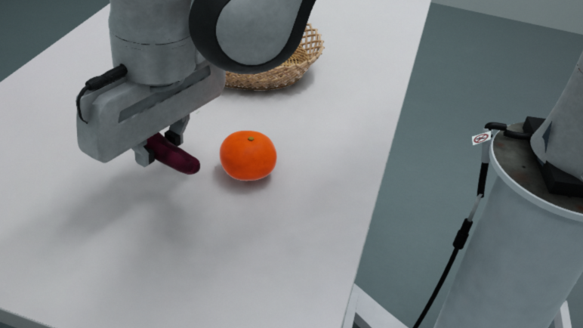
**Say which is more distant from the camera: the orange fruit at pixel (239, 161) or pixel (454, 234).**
pixel (454, 234)

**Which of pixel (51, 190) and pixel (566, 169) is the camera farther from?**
pixel (566, 169)

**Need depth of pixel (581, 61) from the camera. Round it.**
80 cm

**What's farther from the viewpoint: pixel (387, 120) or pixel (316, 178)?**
pixel (387, 120)

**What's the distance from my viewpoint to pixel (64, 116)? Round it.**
84 cm

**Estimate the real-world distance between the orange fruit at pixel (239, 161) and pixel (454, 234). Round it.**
127 cm

